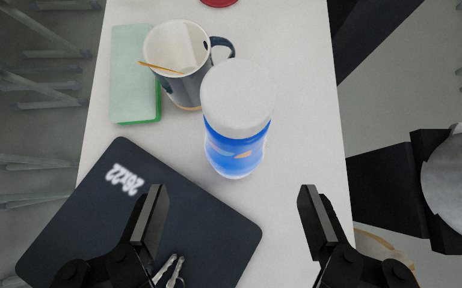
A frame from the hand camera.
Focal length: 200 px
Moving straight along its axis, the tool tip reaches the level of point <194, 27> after 0.190 metres.
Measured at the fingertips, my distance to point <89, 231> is 0.260 metres.
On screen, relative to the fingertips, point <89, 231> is lower.
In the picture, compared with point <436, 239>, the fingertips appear higher.
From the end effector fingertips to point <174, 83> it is 0.156 metres.
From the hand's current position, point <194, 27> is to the left.
